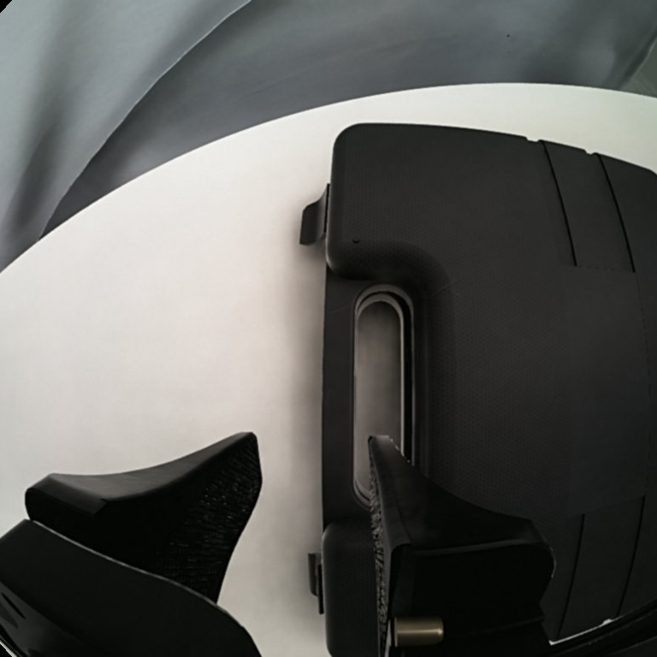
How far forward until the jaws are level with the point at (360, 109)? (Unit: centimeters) 14.1
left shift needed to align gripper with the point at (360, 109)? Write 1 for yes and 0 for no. 0
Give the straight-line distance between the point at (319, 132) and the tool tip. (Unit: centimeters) 21.6
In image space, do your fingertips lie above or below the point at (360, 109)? below
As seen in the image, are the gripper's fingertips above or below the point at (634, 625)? above
